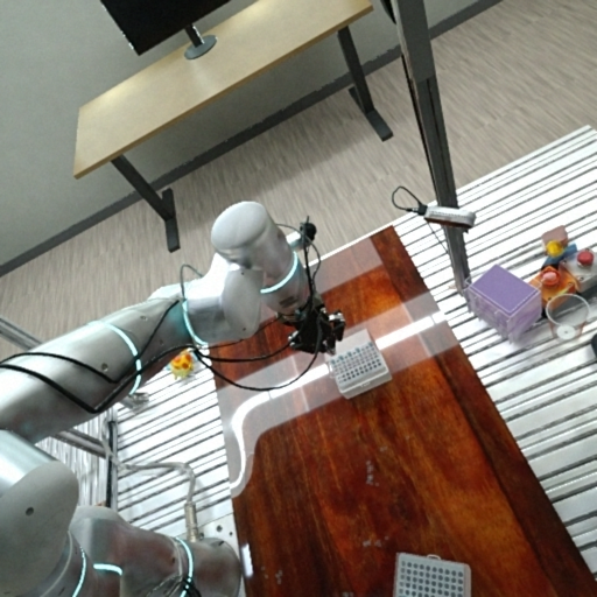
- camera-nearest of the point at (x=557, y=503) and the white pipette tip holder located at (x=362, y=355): The point at (x=557, y=503)
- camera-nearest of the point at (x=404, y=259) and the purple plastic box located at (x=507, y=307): The purple plastic box located at (x=507, y=307)
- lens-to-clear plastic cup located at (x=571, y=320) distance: 100.1 centimetres
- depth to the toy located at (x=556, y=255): 102.8 centimetres
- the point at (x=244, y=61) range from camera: 230.2 centimetres
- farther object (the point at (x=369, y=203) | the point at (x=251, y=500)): The point at (x=369, y=203)
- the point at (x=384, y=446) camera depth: 102.5 centimetres
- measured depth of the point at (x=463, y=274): 108.8 centimetres
